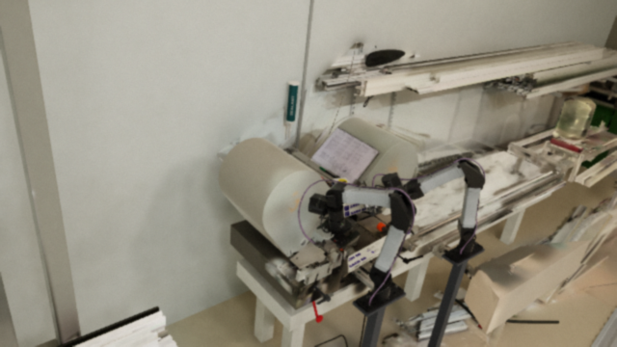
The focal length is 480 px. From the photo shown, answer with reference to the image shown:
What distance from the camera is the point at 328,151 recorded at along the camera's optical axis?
7.812 feet

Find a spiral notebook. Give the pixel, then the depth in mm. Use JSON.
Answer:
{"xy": [347, 163], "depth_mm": 2288}

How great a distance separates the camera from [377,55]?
281.6cm

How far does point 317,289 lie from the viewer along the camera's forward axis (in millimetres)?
2079

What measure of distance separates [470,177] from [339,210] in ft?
1.899

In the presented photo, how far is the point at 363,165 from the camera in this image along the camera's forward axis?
2.238 metres

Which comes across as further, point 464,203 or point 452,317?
point 452,317

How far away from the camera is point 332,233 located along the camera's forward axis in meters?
1.793

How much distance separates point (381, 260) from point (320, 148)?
83.6 cm

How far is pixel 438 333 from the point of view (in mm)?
2352

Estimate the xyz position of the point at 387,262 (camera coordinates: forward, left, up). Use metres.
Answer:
(1.719, -0.279, -0.316)

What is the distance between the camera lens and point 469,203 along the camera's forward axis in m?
2.004

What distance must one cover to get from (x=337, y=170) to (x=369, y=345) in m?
0.801

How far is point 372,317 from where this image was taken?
6.093ft

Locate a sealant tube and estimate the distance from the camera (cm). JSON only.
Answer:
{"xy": [293, 89], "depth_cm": 256.5}

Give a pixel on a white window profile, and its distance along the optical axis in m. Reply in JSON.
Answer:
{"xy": [357, 262], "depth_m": 1.929}

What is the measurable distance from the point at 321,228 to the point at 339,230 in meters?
0.071

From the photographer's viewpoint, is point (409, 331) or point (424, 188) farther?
point (409, 331)

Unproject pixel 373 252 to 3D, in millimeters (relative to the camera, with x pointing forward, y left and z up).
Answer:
(1994, -268, -323)

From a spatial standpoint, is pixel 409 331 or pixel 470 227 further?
pixel 409 331
